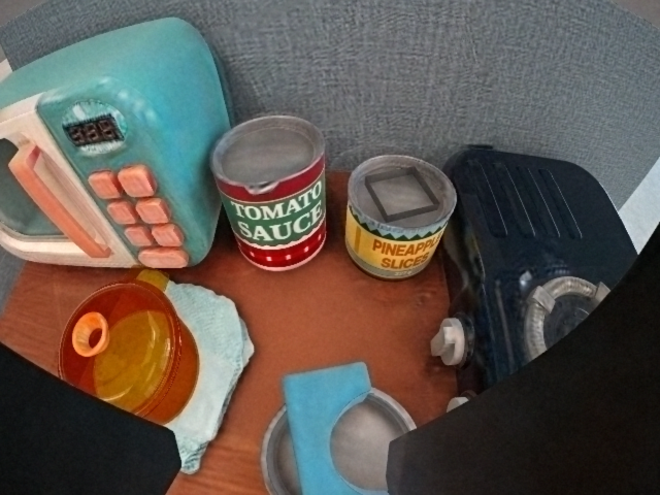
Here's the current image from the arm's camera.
Camera distance of the pineapple can at (x=387, y=257)? A rough figure will do. -> Around 20 cm.
If you measured from the camera, would the blue arch block at (x=339, y=387) or the tomato sauce can at (x=277, y=242) be closer? -> The blue arch block.
is the camera less than 13 cm away from the stove knob at (x=450, y=339) -> Nope.
Tell me how far it is between the tomato sauce can at (x=277, y=242) and the stove knob at (x=450, y=339). A rough figure will do. -> Around 12 cm.
How much farther than the spot at pixel (x=554, y=334) is the spot at pixel (x=347, y=251) from the camera? A rough figure will do. -> Around 8 cm.
Which sits in front relative to the camera, the spot at pixel (x=655, y=318) or the spot at pixel (x=429, y=204)? -> The spot at pixel (x=655, y=318).
